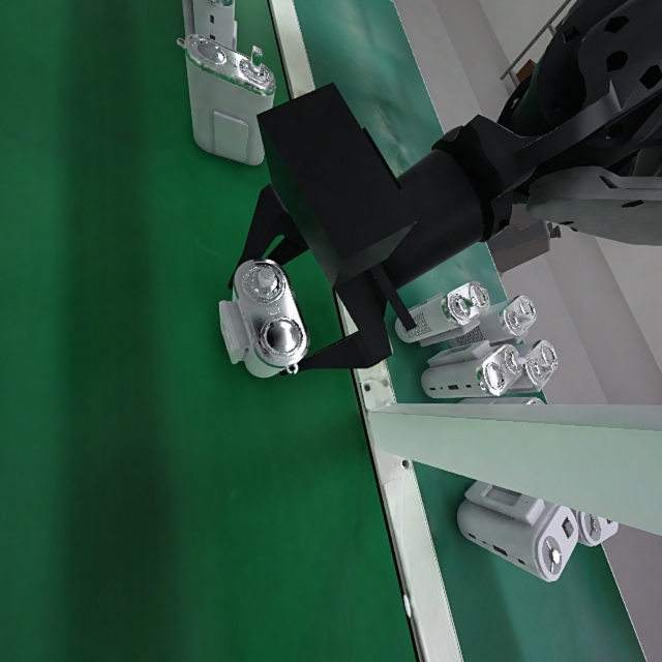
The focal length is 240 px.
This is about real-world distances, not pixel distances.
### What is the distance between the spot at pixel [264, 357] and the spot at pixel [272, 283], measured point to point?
4.5 centimetres

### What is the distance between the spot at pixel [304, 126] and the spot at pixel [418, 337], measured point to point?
25.1 centimetres

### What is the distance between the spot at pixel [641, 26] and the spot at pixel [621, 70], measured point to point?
1.4 centimetres

